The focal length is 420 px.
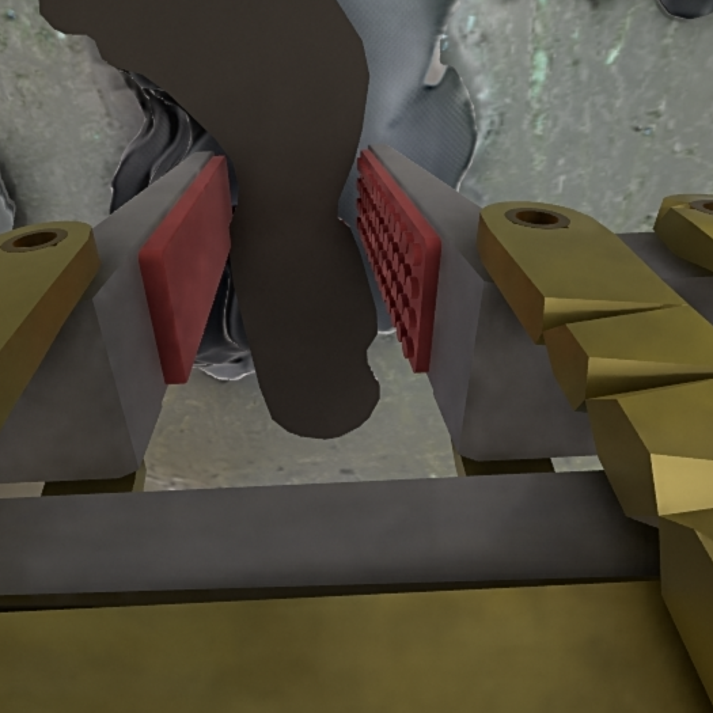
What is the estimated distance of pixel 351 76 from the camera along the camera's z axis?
0.078 m

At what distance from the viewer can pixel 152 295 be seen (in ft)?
0.168

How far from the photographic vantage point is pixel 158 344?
5.6cm

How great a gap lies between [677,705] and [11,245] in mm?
52

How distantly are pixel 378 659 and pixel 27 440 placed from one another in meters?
0.046

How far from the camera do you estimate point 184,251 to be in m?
0.057

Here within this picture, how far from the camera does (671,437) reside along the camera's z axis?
0.074 ft

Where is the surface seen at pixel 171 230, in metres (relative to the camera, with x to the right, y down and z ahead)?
(-0.026, -0.019, 0.053)

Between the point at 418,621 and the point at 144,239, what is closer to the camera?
the point at 418,621

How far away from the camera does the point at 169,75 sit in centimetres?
7.1

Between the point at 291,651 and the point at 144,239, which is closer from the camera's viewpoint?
the point at 291,651

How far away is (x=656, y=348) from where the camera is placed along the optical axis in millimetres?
28

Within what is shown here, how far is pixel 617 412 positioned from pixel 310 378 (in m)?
0.111

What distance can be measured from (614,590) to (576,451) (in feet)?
0.126

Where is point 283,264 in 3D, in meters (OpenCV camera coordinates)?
(-0.020, -0.026, 0.104)

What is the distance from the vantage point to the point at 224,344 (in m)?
0.164

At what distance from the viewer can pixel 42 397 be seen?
4.3 centimetres

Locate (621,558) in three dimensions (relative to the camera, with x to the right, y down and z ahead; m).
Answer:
(0.012, 0.008, 0.025)
